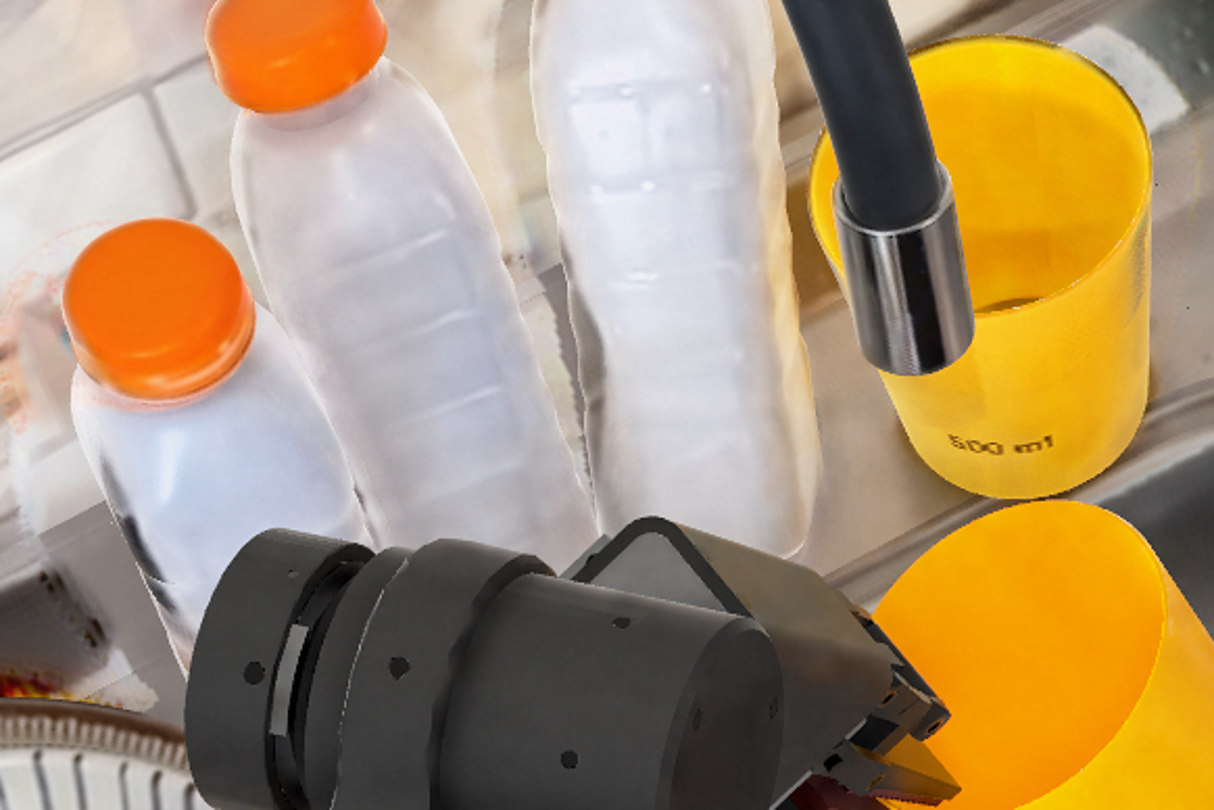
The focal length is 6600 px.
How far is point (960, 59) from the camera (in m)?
1.773
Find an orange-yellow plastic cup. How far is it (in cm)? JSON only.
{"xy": [1071, 806], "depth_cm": 160.3}
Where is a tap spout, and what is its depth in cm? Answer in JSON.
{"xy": [877, 178], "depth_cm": 137.3}
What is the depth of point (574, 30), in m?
1.700
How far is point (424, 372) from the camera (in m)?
1.713
